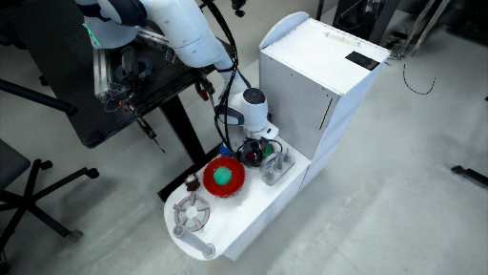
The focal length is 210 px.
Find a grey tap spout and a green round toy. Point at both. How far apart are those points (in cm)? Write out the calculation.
Grey tap spout: pixel (280, 159), depth ≈ 77.2 cm
Green round toy: pixel (223, 174), depth ≈ 78.3 cm
Gap across the image ≈ 21.5 cm
Depth gap = 78.3 − 77.2 = 1.1 cm
Total distance = √(gap across the image² + depth gap²) = √(21.5² + 1.1²) = 21.5 cm
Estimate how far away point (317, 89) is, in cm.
60.2
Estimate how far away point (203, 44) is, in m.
0.526
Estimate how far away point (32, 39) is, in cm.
96.9
